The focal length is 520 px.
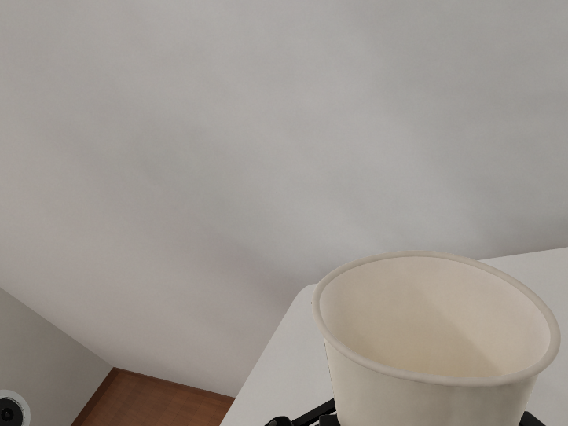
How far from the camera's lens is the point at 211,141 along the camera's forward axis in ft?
2.351

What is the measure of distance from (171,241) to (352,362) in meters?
1.015

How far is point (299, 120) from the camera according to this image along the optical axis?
583 mm

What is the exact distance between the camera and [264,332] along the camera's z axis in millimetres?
1306

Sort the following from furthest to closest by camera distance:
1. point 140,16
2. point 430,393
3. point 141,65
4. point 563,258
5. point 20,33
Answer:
point 20,33 > point 141,65 > point 140,16 > point 563,258 > point 430,393

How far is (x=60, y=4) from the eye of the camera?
64.7cm

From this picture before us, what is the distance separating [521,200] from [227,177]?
16.31 inches

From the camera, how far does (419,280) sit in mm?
198

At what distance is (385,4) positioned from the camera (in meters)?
0.415

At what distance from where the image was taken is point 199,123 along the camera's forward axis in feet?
2.282

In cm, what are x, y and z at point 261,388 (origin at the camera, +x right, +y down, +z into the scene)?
(-3.3, 25.6, 75.9)

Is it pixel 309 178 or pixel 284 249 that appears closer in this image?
pixel 309 178

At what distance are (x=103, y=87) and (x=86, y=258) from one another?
106.6 centimetres

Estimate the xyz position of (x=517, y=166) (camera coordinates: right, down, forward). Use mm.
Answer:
(211, -42, 473)

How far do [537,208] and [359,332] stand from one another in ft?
1.224

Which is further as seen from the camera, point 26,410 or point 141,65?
point 141,65

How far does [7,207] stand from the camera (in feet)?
5.625
